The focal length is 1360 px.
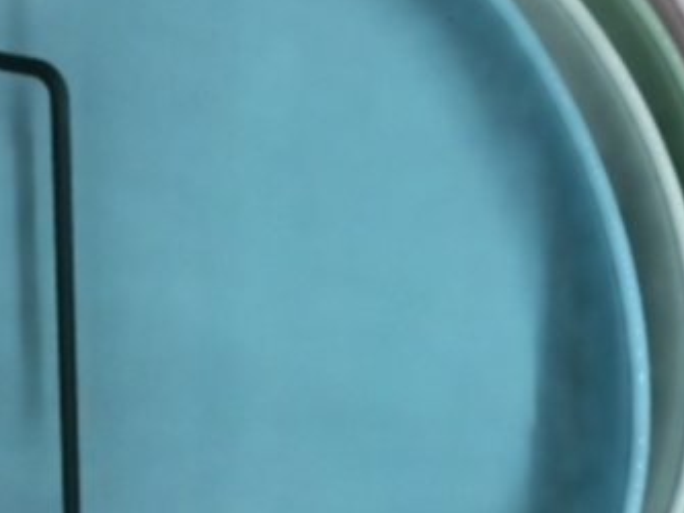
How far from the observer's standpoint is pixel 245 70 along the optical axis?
0.207 metres

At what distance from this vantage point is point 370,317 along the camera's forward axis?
21.0cm

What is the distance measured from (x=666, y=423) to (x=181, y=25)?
0.329 feet

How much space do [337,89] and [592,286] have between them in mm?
47

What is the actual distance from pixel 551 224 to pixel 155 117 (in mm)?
65

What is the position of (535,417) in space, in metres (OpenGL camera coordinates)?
(0.029, -0.024, -0.204)

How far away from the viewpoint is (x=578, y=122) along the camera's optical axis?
0.172 metres

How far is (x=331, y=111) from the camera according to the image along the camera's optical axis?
204 millimetres

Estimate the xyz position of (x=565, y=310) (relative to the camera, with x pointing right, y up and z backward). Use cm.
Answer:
(3.2, -0.8, -19.8)

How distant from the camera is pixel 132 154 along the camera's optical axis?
8.60 inches

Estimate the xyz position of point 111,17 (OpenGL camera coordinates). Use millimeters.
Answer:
(-36, 37, -213)

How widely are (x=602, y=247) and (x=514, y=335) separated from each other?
2.2 cm

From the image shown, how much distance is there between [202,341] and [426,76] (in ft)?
0.194

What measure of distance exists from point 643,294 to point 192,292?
74 mm

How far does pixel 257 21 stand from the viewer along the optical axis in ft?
0.670

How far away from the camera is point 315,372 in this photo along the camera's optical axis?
216 mm

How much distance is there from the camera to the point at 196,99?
212 millimetres

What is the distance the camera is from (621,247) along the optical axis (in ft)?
0.569
